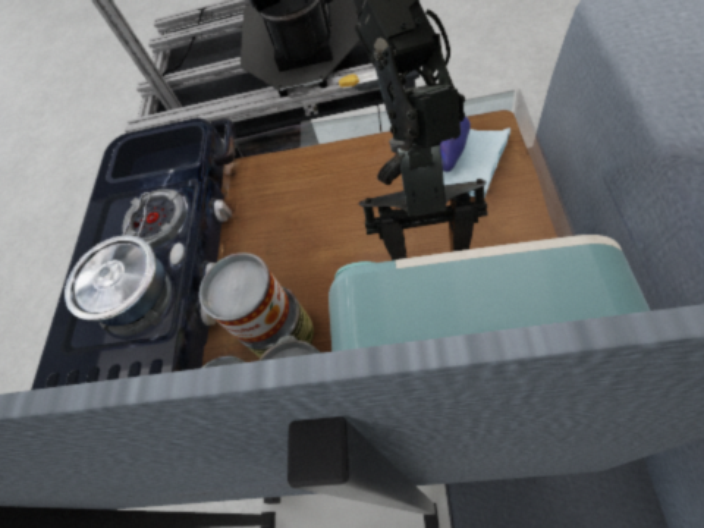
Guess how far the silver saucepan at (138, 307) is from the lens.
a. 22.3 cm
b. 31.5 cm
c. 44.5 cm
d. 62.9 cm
c.
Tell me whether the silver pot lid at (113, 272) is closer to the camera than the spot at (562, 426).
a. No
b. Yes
a.
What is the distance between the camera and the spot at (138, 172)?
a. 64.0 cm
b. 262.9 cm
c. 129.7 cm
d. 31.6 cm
a.
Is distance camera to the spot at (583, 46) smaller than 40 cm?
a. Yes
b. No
b.
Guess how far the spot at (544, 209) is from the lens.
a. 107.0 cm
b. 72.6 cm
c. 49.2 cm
c.
